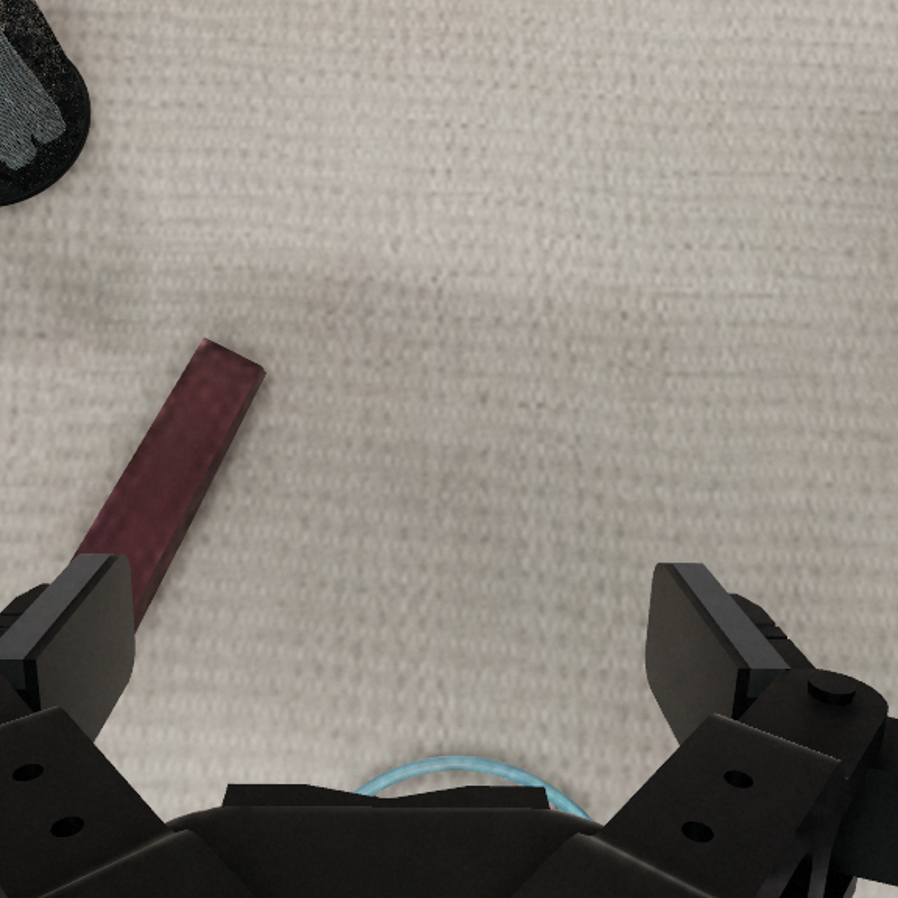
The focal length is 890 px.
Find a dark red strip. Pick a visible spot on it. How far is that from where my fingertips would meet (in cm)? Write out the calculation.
Where the fingertips would meet: pixel (392, 597), depth ≈ 15.3 cm
Dark red strip: pixel (159, 477), depth ≈ 34.2 cm
Ahead = object depth - fingertip depth = 34.2 - 15.3 = 18.9 cm
Right of the fingertips ≈ -9.5 cm
Down from the fingertips ≈ -1.4 cm
Total distance = √(ahead² + right² + down²) = √(18.9² + (-9.5)² + (-1.4)²) = 21.2 cm
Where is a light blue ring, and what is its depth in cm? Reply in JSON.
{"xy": [426, 767], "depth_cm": 32.6}
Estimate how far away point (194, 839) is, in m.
0.066
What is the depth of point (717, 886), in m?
0.066
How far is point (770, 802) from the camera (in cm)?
7.5
